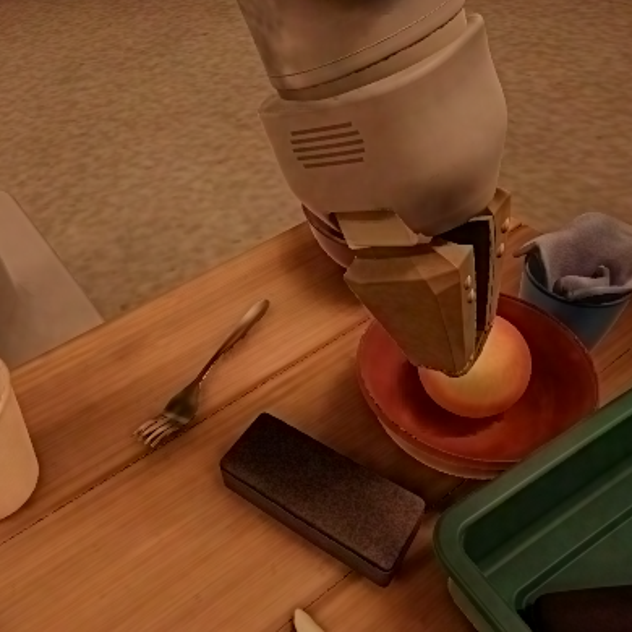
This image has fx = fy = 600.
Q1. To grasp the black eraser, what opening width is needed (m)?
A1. 0.056 m.

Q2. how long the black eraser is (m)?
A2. 0.125 m.

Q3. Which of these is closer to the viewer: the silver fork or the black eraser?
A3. The black eraser.

